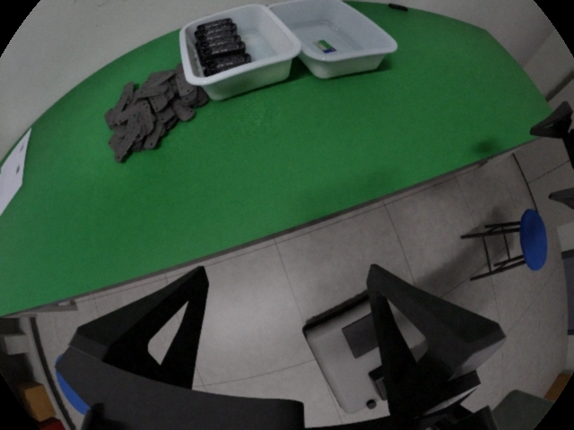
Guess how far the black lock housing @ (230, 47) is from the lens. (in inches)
13.4 inches.
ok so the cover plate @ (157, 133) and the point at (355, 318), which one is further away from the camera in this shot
The point at (355, 318).
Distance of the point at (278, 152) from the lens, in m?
0.350 metres.
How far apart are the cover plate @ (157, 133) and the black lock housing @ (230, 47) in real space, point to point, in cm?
21.6 centimetres.
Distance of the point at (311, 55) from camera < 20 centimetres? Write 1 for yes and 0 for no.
0
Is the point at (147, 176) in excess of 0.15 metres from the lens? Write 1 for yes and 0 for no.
1
